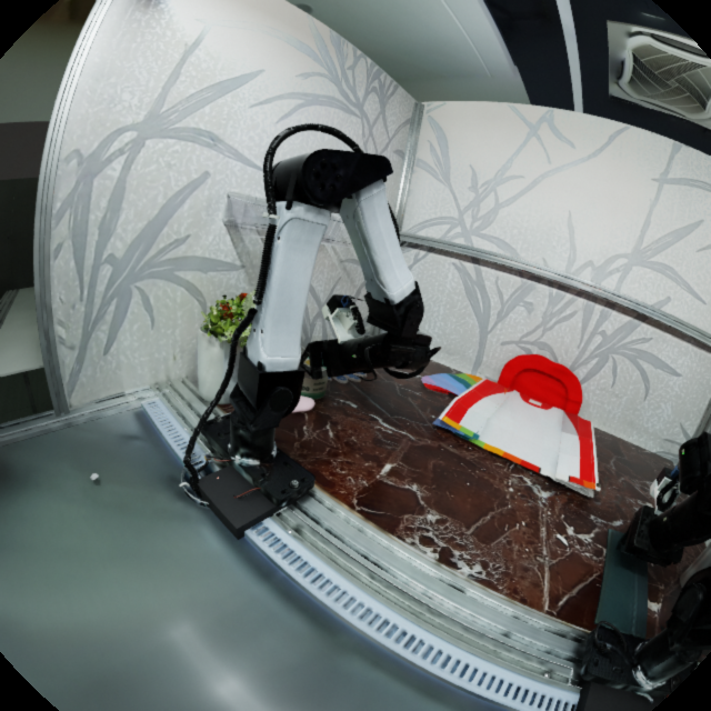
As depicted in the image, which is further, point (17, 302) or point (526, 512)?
point (17, 302)

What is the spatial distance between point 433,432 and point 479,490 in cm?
17.4

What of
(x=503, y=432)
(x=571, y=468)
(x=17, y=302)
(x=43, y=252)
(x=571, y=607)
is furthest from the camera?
(x=17, y=302)

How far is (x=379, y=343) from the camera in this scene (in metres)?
0.492

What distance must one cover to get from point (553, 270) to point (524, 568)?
76.6 centimetres

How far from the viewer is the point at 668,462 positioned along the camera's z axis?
57.5 centimetres

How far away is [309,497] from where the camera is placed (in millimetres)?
404

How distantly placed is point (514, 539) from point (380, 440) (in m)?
0.293

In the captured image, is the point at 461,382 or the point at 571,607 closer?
the point at 571,607

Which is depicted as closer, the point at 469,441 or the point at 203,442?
the point at 203,442

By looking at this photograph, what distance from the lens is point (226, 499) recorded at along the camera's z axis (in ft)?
1.142

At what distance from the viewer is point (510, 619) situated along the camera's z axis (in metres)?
0.243

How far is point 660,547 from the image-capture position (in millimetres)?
225

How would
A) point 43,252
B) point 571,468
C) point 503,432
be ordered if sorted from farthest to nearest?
point 503,432 → point 571,468 → point 43,252

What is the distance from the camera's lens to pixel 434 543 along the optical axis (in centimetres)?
35.5

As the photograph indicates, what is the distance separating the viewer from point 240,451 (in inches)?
15.50

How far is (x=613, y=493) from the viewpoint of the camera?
46.1cm

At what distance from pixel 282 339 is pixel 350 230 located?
16.9cm

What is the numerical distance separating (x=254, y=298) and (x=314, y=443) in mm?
284

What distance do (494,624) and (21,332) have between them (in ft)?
4.397

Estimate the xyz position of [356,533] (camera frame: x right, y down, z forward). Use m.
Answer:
(0.001, 0.223, 0.357)

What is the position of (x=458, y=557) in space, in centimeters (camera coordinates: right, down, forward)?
(13.1, 25.6, 33.5)

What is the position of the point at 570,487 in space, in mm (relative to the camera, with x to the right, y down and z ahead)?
(404, 248, 469)
